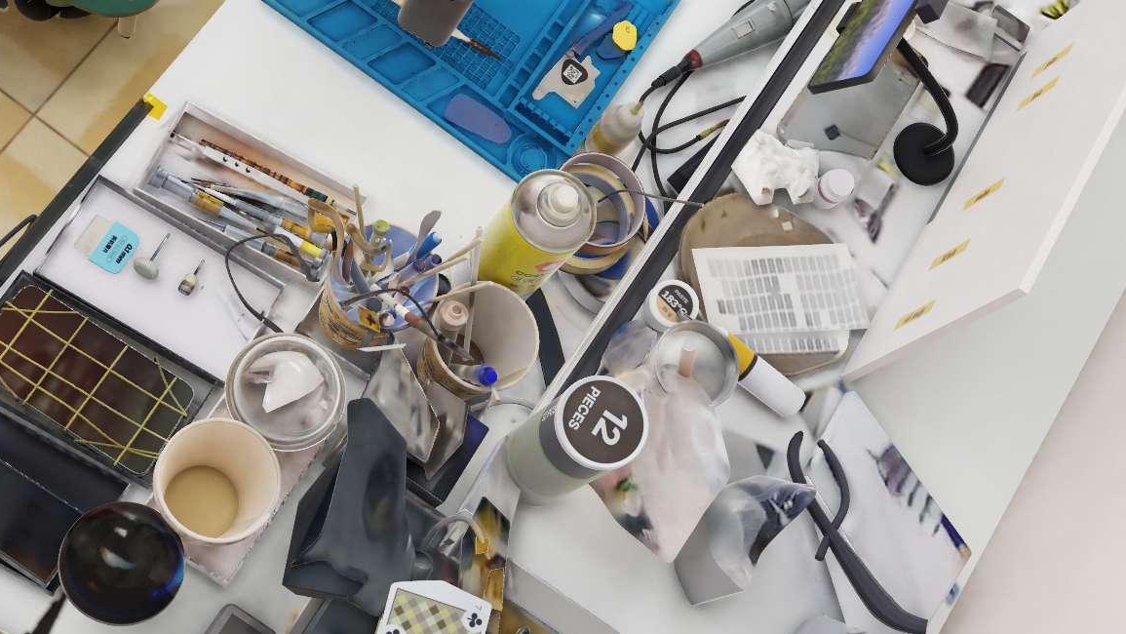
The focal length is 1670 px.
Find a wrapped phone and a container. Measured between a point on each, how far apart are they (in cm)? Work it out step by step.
Wrapped phone: at (125, 429), depth ≈ 128.4 cm
Container: at (257, 388), depth ≈ 118.5 cm
Offset across the image ≈ 12.1 cm
Depth offset = 128.4 - 118.5 = 9.9 cm
Straight-line distance = sqrt(offset across the image^2 + depth offset^2) = sqrt(12.1^2 + 9.9^2) = 15.6 cm
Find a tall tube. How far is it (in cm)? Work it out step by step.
Position in the image: (558, 456)
Edges: (553, 400), (595, 479)
Apparent size = sqrt((595 - 553)^2 + (479 - 400)^2) = 89 px
Real size ≈ 6.4 cm
Depth = focal length * real size / apparent size = 1670 * 6.4 / 89 = 120.1 cm
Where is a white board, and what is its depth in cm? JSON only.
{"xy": [1035, 108], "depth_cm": 134.8}
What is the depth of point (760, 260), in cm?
135.9
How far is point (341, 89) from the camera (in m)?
1.415
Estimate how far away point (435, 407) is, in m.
1.249
